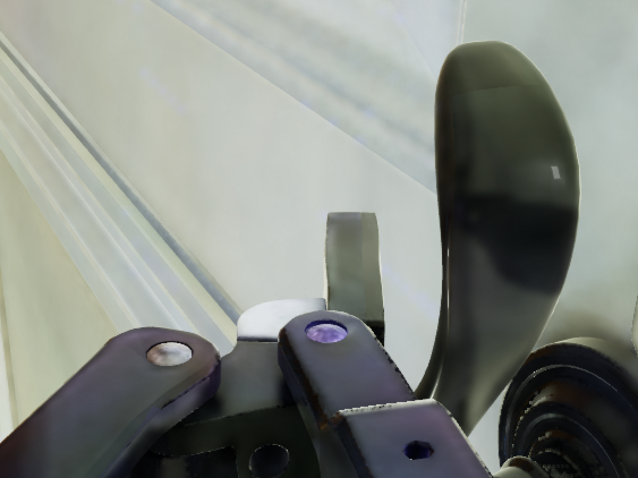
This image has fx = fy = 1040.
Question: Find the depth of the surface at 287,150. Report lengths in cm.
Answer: 34.8 centimetres

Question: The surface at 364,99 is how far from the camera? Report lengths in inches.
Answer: 12.1 inches

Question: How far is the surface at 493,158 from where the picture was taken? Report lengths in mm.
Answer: 151 millimetres

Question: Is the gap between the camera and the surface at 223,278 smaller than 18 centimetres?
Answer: no

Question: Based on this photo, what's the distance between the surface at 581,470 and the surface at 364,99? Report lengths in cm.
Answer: 13.7 centimetres

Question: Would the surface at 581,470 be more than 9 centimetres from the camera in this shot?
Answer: yes

